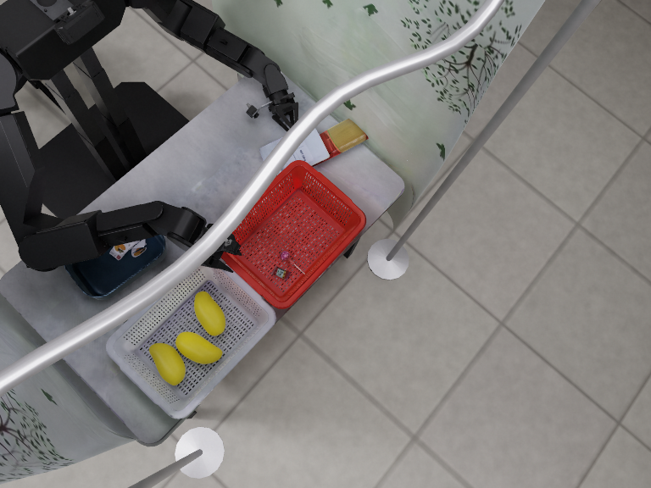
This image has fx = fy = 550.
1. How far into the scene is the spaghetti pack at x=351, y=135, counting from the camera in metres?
1.64 m.
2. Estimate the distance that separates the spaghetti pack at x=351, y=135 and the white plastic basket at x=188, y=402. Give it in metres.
0.87 m.
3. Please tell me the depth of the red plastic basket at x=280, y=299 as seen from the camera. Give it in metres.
1.45 m.
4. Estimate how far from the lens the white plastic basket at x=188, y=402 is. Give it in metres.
1.31 m.
